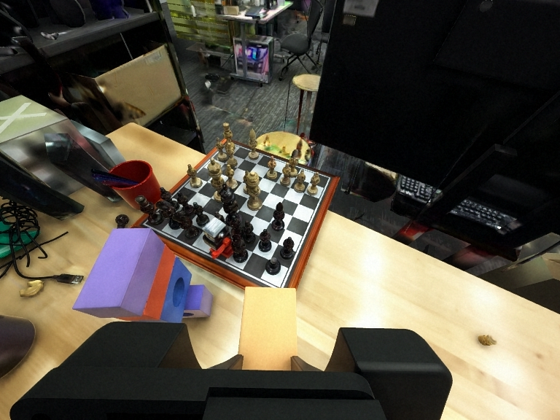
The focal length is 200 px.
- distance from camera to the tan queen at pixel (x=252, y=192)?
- 43.3cm
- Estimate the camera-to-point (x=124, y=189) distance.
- 40.6cm
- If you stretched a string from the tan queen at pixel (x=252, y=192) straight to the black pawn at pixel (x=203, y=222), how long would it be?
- 12.4cm
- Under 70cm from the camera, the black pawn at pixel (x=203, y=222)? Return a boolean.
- true
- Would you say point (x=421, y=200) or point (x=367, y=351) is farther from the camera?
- point (x=421, y=200)
